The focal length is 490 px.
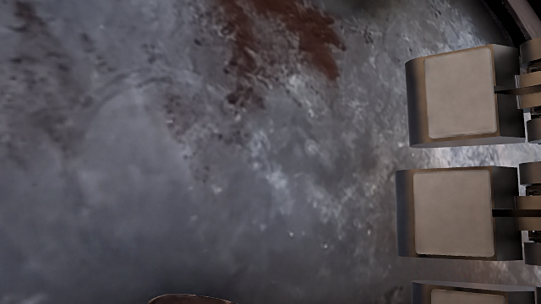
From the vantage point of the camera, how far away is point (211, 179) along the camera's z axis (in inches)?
6.89

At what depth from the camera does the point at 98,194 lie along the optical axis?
0.15m

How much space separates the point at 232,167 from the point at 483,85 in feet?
0.29

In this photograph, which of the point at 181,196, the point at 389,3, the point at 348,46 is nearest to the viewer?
the point at 181,196

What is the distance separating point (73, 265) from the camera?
13.9 cm

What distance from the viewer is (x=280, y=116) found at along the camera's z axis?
8.02 inches

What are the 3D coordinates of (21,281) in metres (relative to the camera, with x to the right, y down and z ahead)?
(-0.066, 0.034, 0.131)

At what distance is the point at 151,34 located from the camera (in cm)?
18.0

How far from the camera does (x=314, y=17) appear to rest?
9.36 inches

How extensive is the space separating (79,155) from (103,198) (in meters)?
0.01

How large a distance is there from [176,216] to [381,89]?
0.443 feet

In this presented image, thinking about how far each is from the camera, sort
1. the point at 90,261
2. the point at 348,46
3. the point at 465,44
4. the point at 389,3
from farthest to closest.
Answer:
the point at 465,44 → the point at 389,3 → the point at 348,46 → the point at 90,261

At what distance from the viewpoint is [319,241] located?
0.20m

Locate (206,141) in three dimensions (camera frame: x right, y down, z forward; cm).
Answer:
(-2.3, -0.4, 17.9)

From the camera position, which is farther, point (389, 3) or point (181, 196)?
point (389, 3)

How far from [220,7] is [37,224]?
0.11m

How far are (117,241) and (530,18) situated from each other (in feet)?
1.03

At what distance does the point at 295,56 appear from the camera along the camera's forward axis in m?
0.22

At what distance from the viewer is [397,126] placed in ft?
0.82

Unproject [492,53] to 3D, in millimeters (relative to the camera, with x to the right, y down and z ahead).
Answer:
(68, -30, 150)

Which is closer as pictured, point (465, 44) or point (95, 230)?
point (95, 230)

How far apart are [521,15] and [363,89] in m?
0.16

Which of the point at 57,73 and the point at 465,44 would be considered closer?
the point at 57,73
